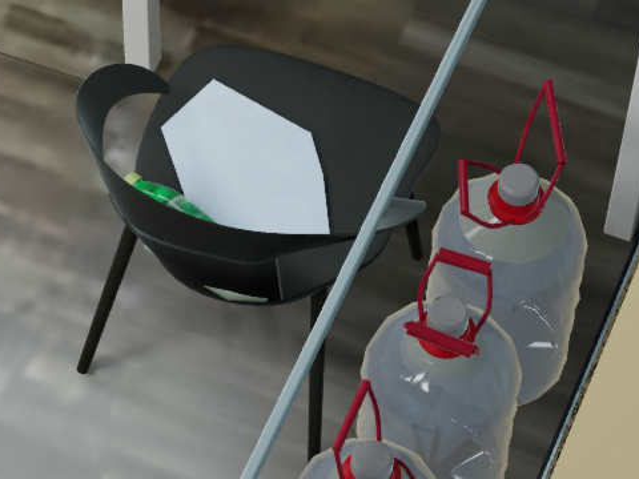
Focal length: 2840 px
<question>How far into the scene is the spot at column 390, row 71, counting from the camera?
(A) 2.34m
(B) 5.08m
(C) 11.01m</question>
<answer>B</answer>
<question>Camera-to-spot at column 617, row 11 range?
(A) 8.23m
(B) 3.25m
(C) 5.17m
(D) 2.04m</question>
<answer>C</answer>
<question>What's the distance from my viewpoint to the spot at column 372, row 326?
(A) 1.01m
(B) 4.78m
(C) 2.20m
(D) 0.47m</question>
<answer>B</answer>
